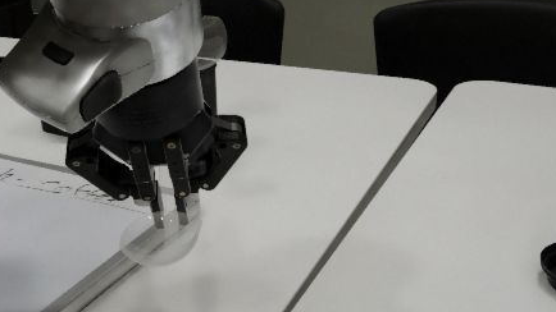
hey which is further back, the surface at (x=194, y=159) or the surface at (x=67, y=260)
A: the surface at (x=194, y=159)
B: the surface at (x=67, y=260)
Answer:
A
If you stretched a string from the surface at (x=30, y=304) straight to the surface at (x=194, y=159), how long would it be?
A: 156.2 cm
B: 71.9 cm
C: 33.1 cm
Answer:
C
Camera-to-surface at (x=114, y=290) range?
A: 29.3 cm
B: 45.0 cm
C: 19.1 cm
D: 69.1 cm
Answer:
D
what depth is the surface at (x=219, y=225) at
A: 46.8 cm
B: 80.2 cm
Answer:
B
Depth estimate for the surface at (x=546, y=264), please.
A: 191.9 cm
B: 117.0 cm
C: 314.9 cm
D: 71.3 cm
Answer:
D
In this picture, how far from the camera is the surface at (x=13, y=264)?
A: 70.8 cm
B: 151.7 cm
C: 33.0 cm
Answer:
A
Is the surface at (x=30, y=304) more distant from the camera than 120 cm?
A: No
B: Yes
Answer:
A
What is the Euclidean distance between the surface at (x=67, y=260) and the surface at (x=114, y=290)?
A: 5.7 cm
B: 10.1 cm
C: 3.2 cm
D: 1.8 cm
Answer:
A
